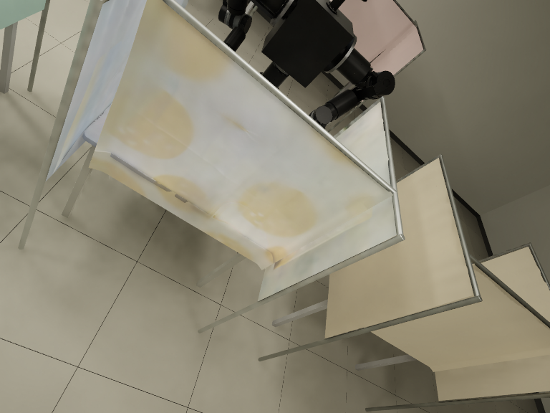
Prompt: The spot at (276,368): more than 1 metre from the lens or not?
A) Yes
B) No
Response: A

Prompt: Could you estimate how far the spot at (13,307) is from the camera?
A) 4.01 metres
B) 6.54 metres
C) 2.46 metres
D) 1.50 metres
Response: D

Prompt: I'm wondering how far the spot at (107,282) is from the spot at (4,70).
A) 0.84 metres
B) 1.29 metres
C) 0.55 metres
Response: B

